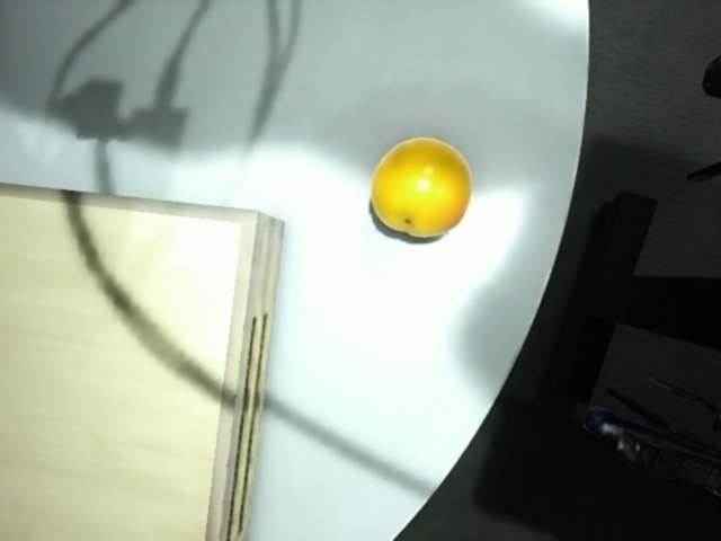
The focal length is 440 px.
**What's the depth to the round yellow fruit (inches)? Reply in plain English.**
9.4 inches, roughly.

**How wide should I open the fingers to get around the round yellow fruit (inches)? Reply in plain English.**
Around 2.3 inches, I'd say.

